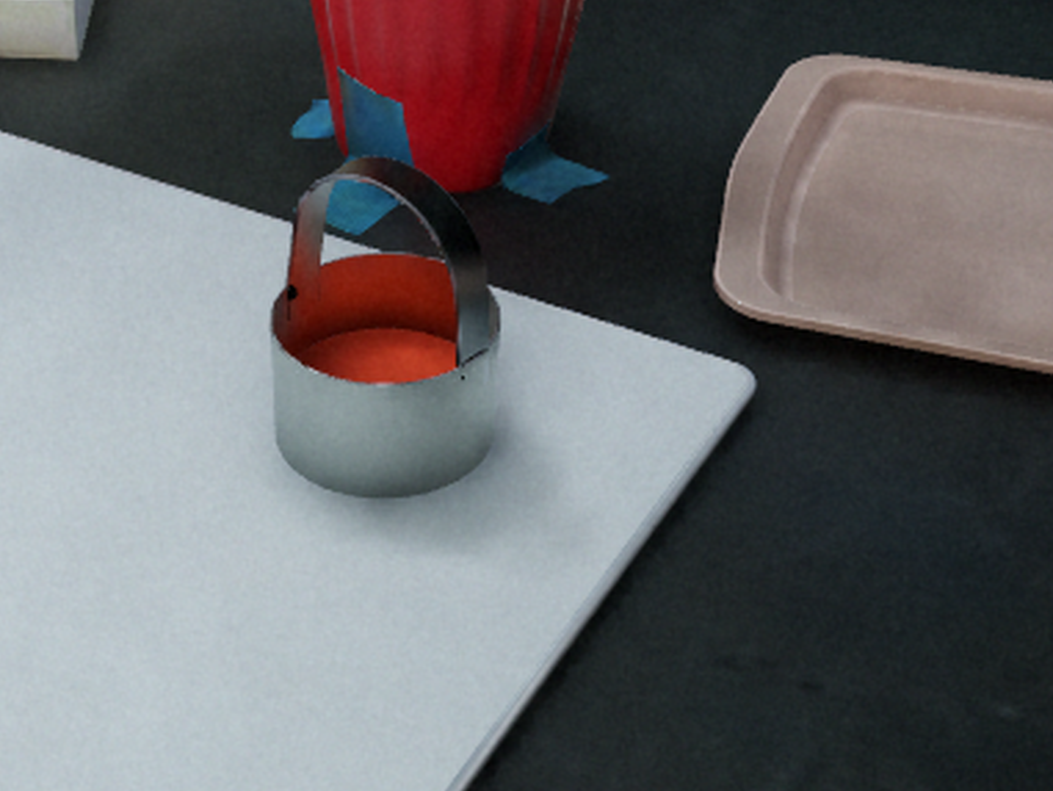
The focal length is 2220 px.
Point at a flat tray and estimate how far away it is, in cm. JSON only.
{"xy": [858, 183], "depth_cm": 64.8}
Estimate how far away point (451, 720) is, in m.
0.47
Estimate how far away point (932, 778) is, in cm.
46.2
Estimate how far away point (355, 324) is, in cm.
56.5
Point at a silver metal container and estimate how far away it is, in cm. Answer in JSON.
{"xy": [308, 407], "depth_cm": 52.2}
